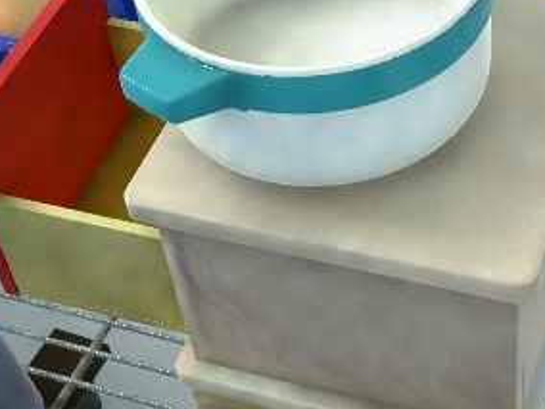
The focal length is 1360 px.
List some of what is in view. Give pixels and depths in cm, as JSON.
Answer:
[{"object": "white pot", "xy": [313, 56], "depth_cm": 51.1}]

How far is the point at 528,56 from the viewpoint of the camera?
0.50 metres

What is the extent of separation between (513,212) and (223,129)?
10.0 centimetres

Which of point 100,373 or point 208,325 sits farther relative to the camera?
point 100,373

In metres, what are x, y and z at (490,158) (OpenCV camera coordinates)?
(0.076, -0.016, 0.468)

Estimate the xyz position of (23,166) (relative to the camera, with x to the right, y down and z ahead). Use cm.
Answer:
(-10.2, -1.6, 56.9)

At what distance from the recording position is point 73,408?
1502 millimetres

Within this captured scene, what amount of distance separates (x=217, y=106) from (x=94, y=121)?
195 millimetres

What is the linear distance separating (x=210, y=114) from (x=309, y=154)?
37mm

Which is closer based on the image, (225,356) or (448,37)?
(448,37)

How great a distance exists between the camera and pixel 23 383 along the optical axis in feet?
2.21

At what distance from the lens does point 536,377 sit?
52.4 cm

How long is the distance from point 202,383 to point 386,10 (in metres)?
0.17

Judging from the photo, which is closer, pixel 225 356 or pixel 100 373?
pixel 225 356

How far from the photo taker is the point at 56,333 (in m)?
1.56

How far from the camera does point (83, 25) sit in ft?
1.94

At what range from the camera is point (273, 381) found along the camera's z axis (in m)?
0.54

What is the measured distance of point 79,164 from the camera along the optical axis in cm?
61.2
